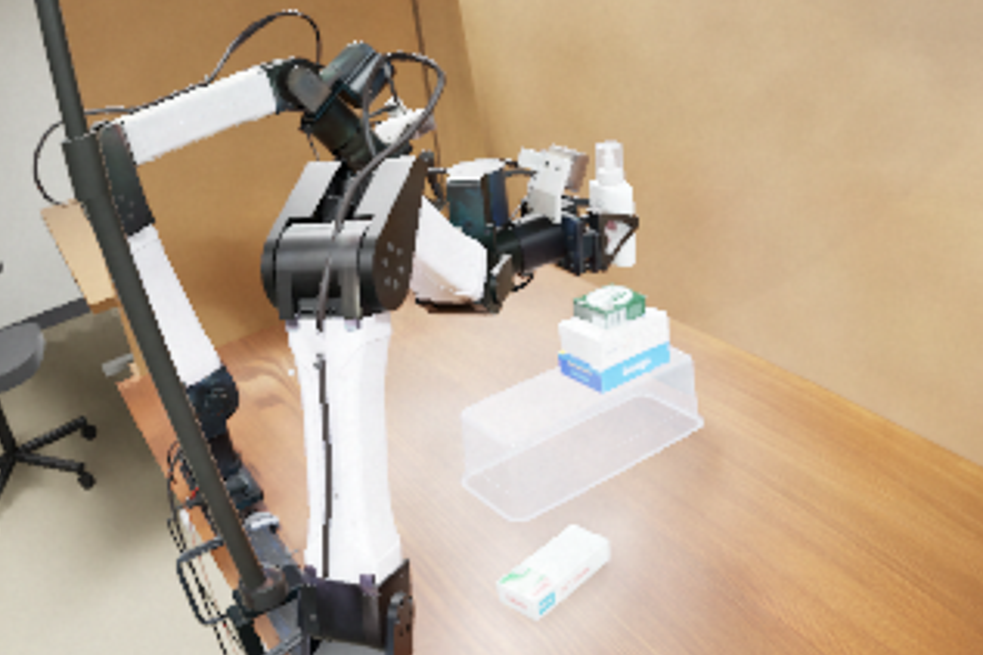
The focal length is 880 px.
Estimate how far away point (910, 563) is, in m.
0.845
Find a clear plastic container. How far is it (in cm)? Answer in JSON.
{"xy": [538, 467], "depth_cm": 98.7}
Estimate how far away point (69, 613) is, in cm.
212.9
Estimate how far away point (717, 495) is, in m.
0.995
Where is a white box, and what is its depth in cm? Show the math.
Location: (556, 563)
Opposite edges: (508, 607), (601, 537)
Apparent span = √((601 − 508)² + (607 − 537)²) = 116 px
Real span ≈ 12.5 cm
Depth = focal length × real span ÷ apparent span = 880 × 12.5 ÷ 116 = 94.8 cm
